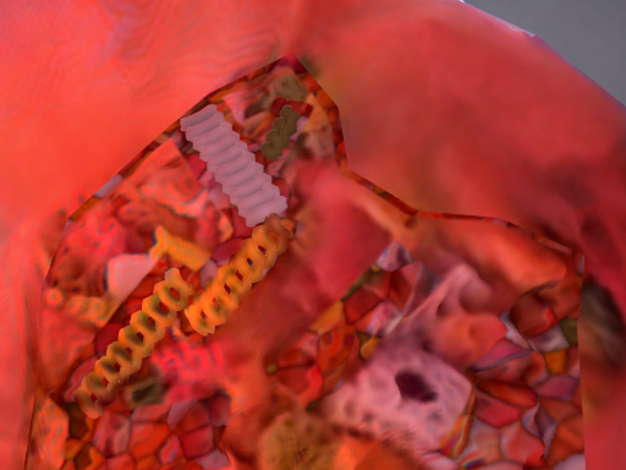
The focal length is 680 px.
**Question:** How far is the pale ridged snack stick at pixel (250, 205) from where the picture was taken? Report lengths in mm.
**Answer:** 239 millimetres

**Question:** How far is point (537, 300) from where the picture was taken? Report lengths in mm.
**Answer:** 210 millimetres

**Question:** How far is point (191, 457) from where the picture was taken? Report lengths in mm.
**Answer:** 209 millimetres

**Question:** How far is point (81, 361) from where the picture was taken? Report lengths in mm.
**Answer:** 243 millimetres

